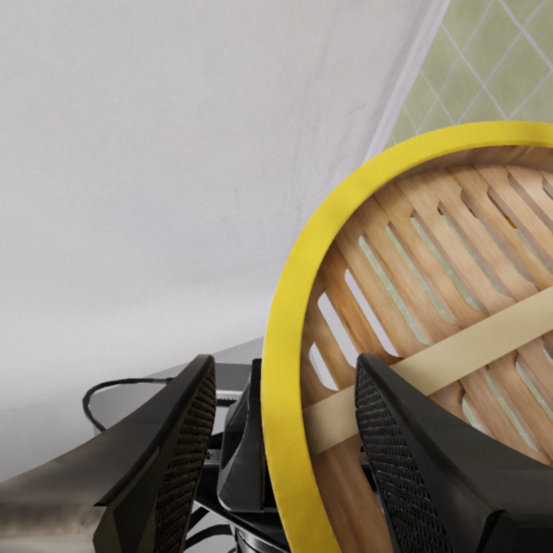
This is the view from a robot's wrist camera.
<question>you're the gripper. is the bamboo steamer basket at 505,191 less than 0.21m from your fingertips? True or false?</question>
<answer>True</answer>
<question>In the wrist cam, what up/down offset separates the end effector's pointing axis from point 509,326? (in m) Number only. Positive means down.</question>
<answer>-0.010</answer>
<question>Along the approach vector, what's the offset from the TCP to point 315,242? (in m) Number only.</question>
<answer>0.019</answer>
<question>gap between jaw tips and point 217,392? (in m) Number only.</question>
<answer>0.155</answer>
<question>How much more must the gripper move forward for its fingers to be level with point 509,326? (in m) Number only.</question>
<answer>0.016</answer>
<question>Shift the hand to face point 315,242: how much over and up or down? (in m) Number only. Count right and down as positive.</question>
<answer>0.012, -0.042</answer>
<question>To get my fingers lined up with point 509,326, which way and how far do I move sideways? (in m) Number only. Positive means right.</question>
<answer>0.088</answer>
